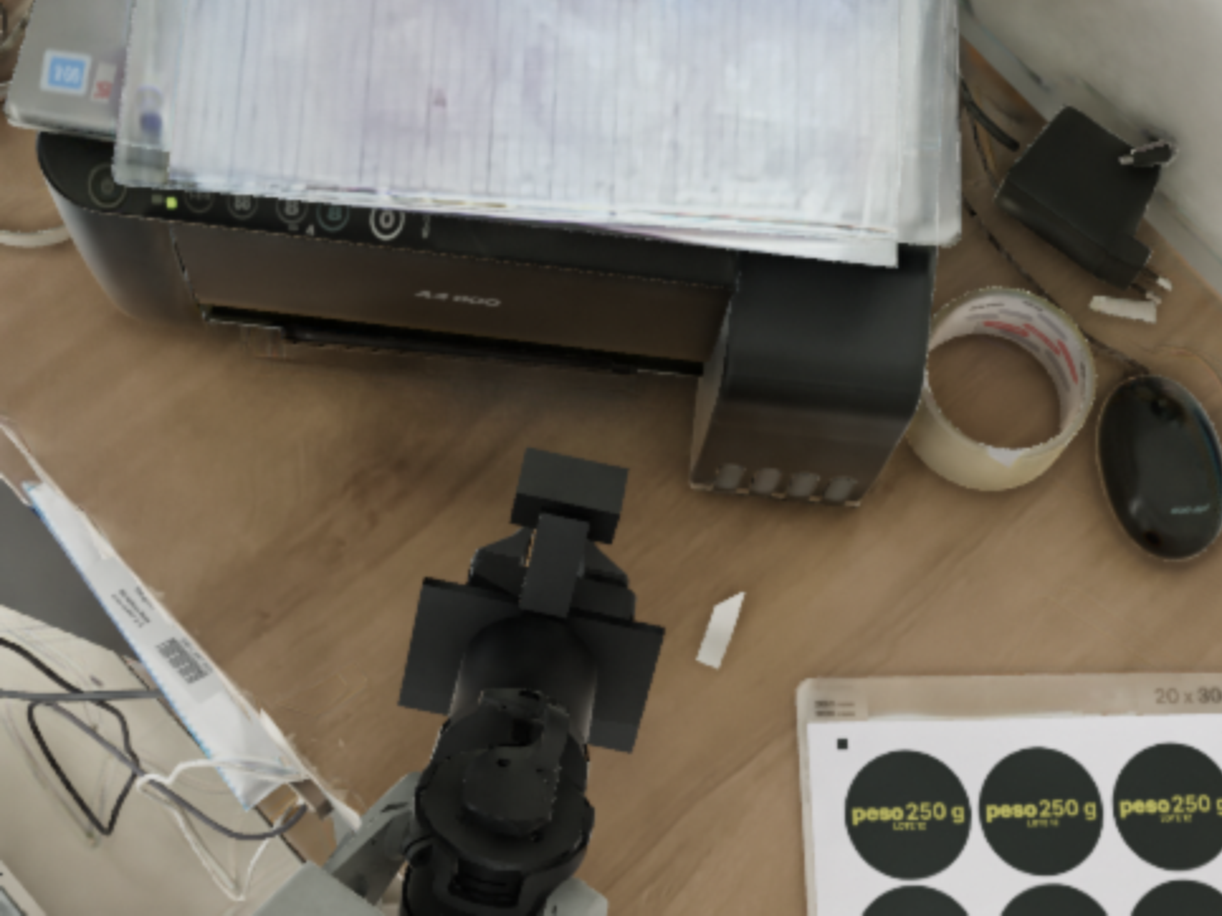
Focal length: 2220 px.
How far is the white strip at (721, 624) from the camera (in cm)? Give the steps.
Physical span ≈ 3.4 cm
Edge pixels: (707, 665), (731, 597)
Apparent span = √((731 − 707)² + (665 − 597)²) = 72 px
Depth = focal length × physical span / apparent span = 2220 × 3.4 / 72 = 104.8 cm
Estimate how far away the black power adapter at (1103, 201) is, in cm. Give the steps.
Physical span ≈ 6.9 cm
Edge pixels: (1073, 263), (1132, 144)
Apparent span = √((1132 − 1073)² + (263 − 144)²) = 133 px
Depth = focal length × physical span / apparent span = 2220 × 6.9 / 133 = 115.2 cm
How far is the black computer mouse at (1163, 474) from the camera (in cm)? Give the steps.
Physical span ≈ 9.5 cm
Edge pixels: (1131, 377), (1191, 556)
Apparent span = √((1191 − 1131)² + (556 − 377)²) = 189 px
Depth = focal length × physical span / apparent span = 2220 × 9.5 / 189 = 111.6 cm
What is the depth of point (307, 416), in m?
1.071
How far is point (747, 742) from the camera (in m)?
1.049
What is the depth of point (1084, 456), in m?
1.124
